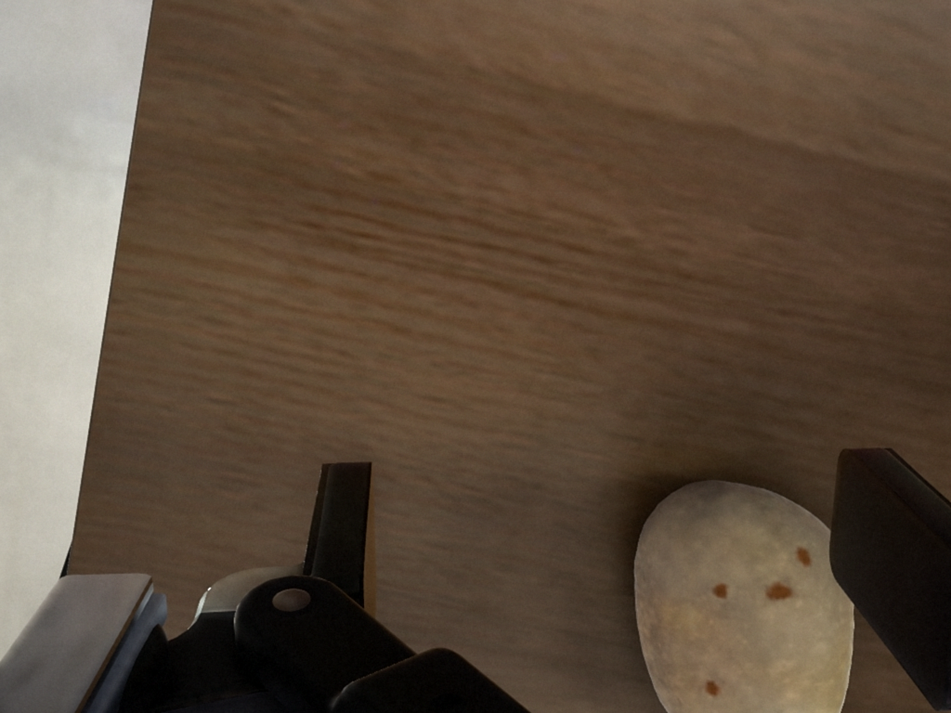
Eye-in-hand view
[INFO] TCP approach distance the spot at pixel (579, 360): 44 millimeters
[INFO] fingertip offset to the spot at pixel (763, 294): right by 40 millimeters, up by 19 millimeters and forward by 45 millimeters
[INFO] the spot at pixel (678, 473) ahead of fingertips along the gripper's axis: 44 millimeters
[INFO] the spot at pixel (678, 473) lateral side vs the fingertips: right
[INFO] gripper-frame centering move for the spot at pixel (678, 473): right by 25 millimeters and down by 17 millimeters
